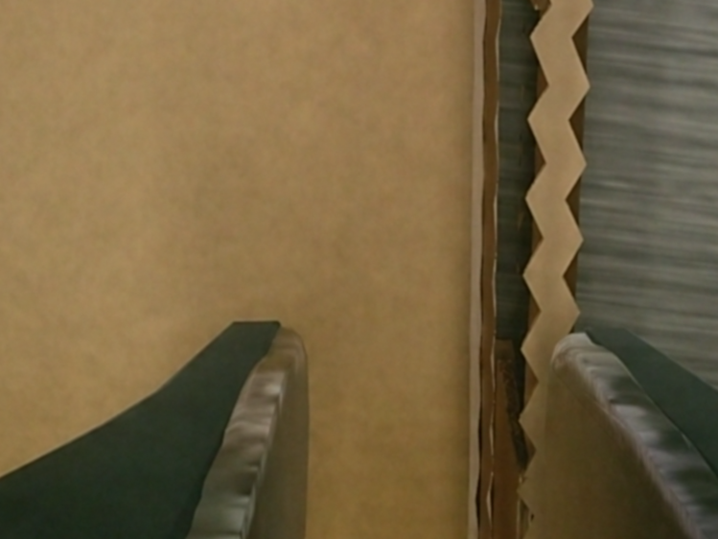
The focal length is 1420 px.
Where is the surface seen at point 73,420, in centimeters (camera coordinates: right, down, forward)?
(-3.7, 1.9, 18.3)

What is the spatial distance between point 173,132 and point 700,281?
6.7 cm

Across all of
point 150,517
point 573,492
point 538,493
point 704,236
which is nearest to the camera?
point 150,517

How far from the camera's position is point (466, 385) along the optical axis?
0.179 metres

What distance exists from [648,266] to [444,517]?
0.138ft

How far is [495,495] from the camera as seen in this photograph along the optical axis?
6.96 inches

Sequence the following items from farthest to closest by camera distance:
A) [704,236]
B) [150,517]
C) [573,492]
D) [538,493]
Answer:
[704,236] → [538,493] → [573,492] → [150,517]

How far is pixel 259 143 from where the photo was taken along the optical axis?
170 mm

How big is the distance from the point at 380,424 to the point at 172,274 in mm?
32

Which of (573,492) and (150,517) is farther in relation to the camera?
(573,492)

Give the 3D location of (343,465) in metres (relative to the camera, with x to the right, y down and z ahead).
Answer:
(-0.002, 0.025, 0.184)

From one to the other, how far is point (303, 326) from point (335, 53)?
3.5 cm

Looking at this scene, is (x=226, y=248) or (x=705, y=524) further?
(x=226, y=248)

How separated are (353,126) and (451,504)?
5.2 centimetres

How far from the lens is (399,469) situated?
0.183 meters

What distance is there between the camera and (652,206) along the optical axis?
172 mm

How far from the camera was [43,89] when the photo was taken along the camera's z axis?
0.553 feet

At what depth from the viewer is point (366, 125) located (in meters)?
0.168

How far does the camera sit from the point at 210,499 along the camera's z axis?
3.01 inches

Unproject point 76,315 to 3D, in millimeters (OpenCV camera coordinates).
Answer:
(-35, 6, 178)

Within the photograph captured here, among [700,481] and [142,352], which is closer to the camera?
[700,481]

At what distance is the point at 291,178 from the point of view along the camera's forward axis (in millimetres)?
171

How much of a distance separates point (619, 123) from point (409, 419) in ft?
0.150
